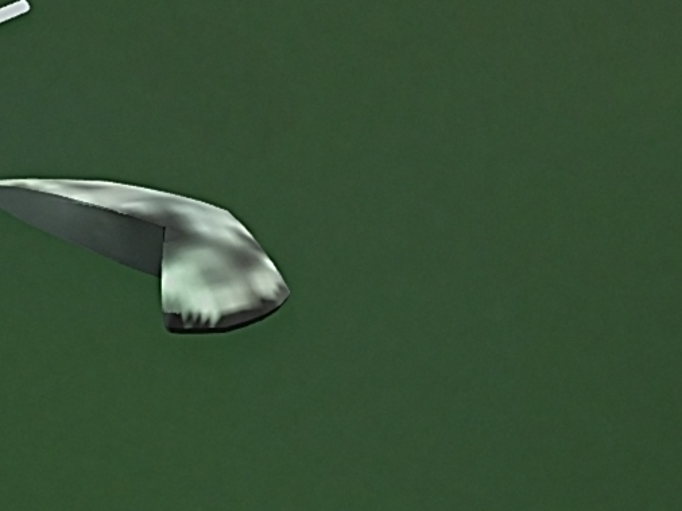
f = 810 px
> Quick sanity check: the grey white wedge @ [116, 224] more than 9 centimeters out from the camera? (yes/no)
Yes
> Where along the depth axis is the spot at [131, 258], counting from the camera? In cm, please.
Approx. 20.1 centimeters
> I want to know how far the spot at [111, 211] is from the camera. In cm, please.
Approx. 19.8 centimeters
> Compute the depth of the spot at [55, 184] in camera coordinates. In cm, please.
Approx. 20.5 centimeters
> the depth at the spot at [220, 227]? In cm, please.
Approx. 20.4 centimeters
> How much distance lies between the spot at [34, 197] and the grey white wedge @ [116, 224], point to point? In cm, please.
Approx. 2.4 centimeters
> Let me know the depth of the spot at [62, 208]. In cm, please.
Approx. 20.0 centimeters
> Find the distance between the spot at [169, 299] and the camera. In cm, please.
Approx. 17.9 centimeters
